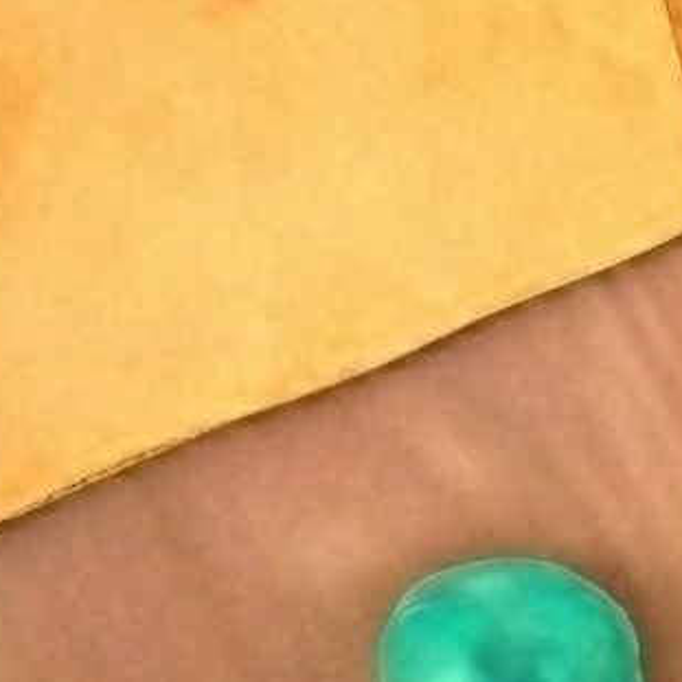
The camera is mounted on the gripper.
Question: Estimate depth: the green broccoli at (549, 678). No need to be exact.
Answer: 24 cm

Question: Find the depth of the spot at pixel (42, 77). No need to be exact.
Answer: 27 cm

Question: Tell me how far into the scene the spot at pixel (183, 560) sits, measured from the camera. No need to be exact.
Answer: 28 cm

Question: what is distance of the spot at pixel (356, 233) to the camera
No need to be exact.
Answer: 27 cm

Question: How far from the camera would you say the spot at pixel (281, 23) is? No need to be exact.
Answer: 27 cm

